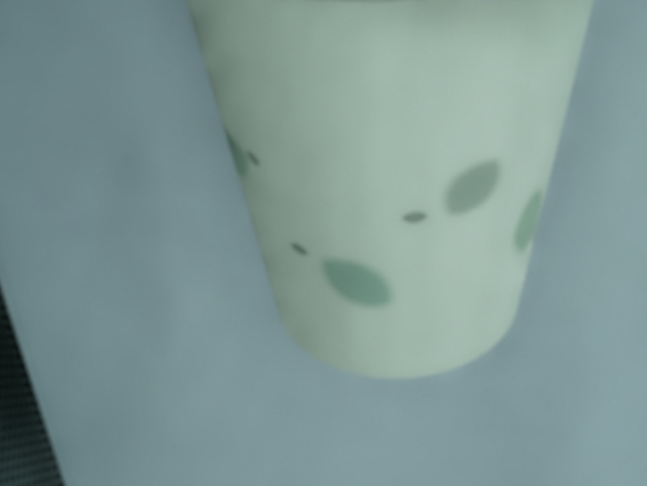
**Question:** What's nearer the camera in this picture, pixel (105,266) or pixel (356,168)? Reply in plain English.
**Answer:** Comparing pixel (105,266) with pixel (356,168), the nearer to the camera is pixel (356,168).

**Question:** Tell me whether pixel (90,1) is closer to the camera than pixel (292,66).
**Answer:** No.

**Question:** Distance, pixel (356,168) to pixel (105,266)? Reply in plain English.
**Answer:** The straight-line distance between pixel (356,168) and pixel (105,266) is 10.3 cm.

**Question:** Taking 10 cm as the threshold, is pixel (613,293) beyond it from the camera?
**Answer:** Yes.

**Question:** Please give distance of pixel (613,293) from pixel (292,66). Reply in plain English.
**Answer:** distance from pixel (613,293) to pixel (292,66) is roughly 13.0 cm

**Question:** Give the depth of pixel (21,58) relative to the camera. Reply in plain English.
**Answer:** The camera is separated from pixel (21,58) by 20.6 cm.

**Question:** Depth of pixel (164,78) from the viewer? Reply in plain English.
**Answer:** Judging by eye, pixel (164,78) is 20.8 cm from the camera.

